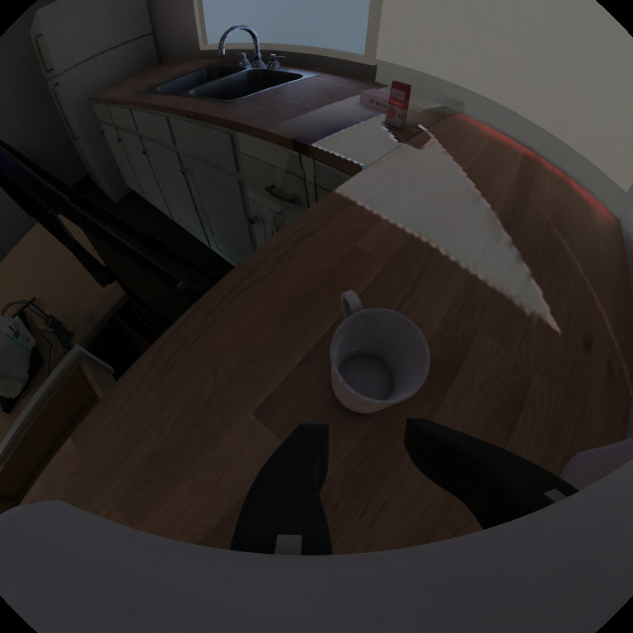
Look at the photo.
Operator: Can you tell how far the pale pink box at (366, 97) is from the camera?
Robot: 63.9 centimetres.
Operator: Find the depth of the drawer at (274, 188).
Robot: 72.8 centimetres.
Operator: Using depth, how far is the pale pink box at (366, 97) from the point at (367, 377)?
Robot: 75.7 centimetres.
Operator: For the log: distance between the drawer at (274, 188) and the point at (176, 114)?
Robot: 46.7 centimetres.
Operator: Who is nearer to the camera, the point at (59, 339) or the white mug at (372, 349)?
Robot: The white mug at (372, 349).
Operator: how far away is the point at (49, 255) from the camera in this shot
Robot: 55.4 centimetres.
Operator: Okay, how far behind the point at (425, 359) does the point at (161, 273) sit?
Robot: 21.6 centimetres.
